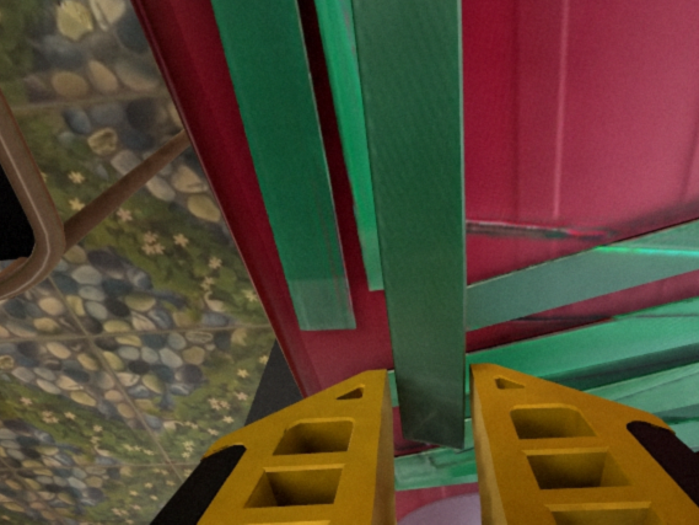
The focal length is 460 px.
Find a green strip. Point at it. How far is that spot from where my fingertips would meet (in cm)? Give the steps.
Where the fingertips would meet: at (429, 380), depth: about 9.8 cm
Green strip: at (409, 226), depth: about 7.5 cm
Ahead = object depth - fingertip depth = 7.5 - 9.8 = -2.3 cm
Right of the fingertips: about -0.5 cm
Down from the fingertips: about -3.1 cm
Distance = sqrt(ahead^2 + right^2 + down^2) = sqrt((-2.3)^2 + (-0.5)^2 + (-3.1)^2) = 3.9 cm
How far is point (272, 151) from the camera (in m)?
0.106
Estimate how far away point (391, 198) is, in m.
0.073
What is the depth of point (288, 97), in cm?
9.9
